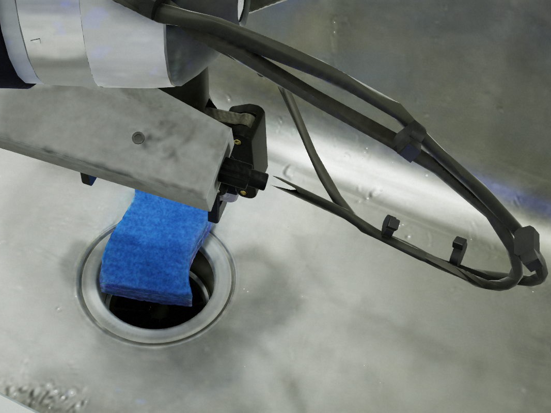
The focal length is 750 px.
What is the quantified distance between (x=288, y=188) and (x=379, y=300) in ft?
0.410

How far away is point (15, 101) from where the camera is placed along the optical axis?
0.346m

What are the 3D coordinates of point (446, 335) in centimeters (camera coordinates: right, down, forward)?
(12.7, 9.6, 55.8)

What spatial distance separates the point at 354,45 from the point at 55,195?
0.269 meters

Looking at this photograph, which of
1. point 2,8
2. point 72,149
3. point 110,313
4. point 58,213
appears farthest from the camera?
point 58,213

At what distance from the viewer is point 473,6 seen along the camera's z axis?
527 mm

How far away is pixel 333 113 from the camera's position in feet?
0.733

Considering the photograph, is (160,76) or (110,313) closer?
(160,76)

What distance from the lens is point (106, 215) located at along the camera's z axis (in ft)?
1.992

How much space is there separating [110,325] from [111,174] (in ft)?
0.767

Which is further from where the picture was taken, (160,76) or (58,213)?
(58,213)

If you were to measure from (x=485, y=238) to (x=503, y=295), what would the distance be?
5.3 centimetres

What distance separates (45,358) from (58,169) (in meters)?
0.175

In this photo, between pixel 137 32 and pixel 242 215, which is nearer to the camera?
pixel 137 32

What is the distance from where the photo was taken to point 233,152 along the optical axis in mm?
444

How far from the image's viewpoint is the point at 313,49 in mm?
608

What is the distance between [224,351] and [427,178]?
22.7cm

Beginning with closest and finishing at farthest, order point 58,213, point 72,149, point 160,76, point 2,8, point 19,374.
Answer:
point 2,8
point 160,76
point 72,149
point 19,374
point 58,213

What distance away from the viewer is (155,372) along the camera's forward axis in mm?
524

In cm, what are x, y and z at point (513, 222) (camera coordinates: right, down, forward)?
(8.1, 0.5, 25.7)

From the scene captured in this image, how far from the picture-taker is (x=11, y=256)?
1.873ft

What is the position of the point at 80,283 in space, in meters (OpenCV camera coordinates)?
(-0.147, 0.058, 0.569)

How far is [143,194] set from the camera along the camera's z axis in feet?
1.948
